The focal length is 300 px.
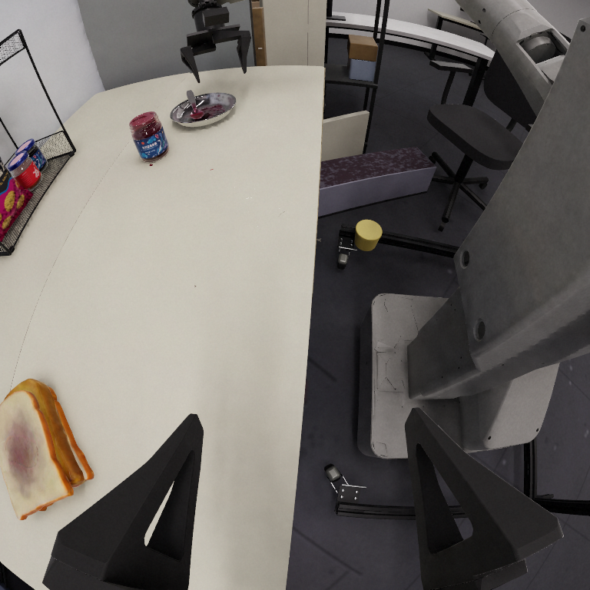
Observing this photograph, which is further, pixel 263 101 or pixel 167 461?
pixel 263 101

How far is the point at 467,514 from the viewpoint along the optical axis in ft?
0.197

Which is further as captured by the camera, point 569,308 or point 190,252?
point 190,252

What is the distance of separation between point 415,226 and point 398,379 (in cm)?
88.6

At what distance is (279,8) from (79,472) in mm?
1273

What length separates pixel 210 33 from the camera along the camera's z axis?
0.390 m

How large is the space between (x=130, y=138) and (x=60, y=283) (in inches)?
14.31

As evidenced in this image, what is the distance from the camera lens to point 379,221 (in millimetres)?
1383

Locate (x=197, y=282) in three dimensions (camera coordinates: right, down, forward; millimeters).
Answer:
(-116, -15, 339)

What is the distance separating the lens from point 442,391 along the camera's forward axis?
0.591m

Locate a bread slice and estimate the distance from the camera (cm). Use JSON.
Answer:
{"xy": [35, 475], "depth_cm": 18.6}

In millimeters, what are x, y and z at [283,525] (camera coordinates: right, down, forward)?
(-11, 213, 217)

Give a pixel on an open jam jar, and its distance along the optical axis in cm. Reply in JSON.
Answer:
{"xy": [144, 130], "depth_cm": 39.9}

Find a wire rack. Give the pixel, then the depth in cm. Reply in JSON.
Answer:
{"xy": [6, 253], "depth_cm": 37.1}

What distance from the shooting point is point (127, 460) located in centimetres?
24.1

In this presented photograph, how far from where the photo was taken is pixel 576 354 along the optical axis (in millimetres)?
347

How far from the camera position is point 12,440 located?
0.200 meters

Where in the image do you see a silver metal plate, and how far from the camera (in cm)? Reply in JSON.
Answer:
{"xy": [223, 105], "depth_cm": 55.1}

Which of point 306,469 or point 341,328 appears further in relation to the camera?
point 341,328

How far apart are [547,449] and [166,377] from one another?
146.4cm

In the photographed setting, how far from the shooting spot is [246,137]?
1.586 feet
